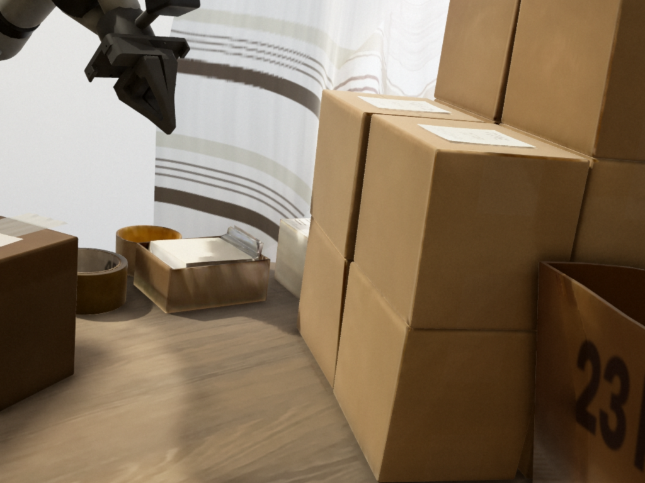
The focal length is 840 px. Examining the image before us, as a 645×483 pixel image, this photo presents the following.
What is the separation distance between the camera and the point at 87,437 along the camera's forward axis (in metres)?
0.65

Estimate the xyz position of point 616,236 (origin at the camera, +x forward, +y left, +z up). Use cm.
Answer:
(61.0, -21.3, 0.4)

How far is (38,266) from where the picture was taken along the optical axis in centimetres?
66.9

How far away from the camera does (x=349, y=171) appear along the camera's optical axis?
72.1 cm

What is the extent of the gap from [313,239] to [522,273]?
0.30 m

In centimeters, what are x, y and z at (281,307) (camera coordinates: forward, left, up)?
(95.8, 4.7, -7.5)

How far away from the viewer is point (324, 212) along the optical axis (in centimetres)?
80.3

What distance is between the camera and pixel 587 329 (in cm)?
53.9

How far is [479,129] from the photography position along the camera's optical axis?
0.66 metres

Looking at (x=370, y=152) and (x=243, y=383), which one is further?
(x=243, y=383)

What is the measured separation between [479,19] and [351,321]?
30.0cm

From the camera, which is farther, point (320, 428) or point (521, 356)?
point (320, 428)

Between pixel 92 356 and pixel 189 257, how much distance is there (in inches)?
7.22

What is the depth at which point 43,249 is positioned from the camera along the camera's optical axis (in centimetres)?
66.9

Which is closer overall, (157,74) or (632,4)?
(632,4)

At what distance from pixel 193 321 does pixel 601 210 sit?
45.5 centimetres

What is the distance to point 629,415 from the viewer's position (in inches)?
20.02
